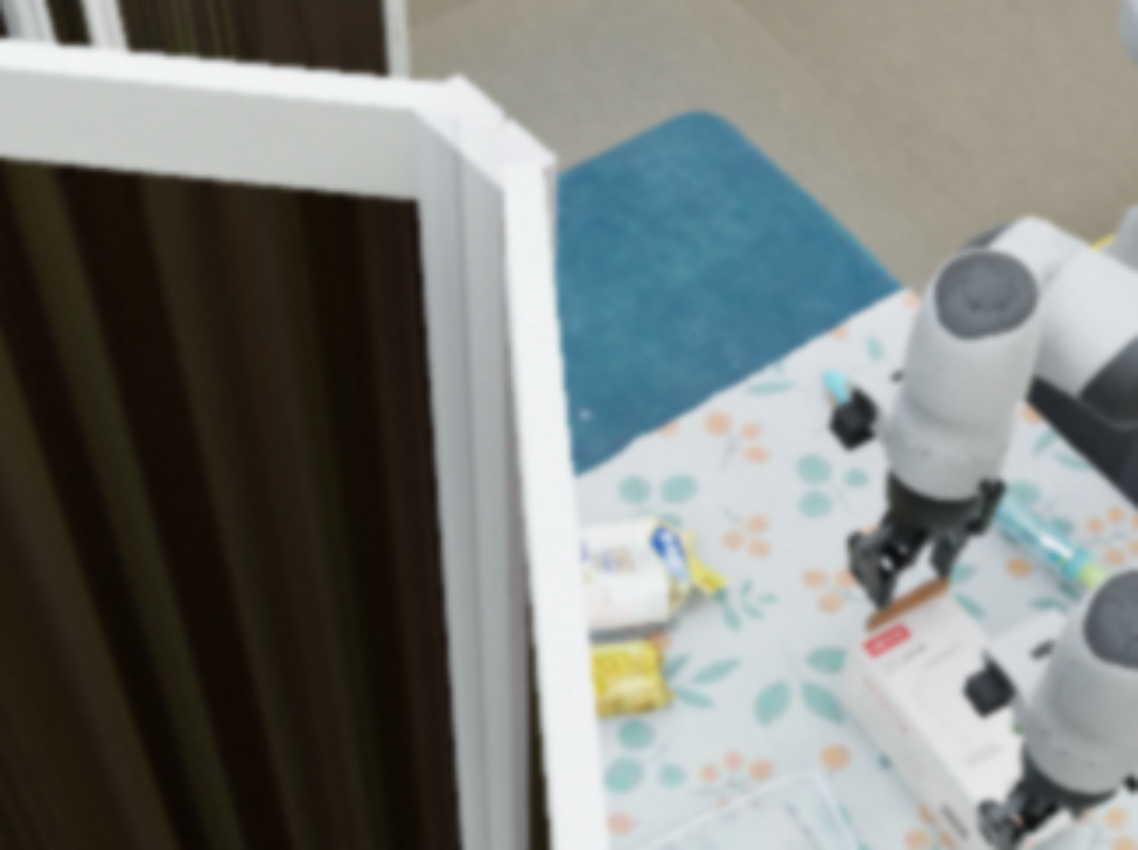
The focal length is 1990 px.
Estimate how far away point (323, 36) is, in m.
2.354
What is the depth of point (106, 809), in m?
1.146
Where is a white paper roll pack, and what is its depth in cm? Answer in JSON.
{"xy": [660, 561], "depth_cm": 171.2}
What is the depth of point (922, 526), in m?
1.484
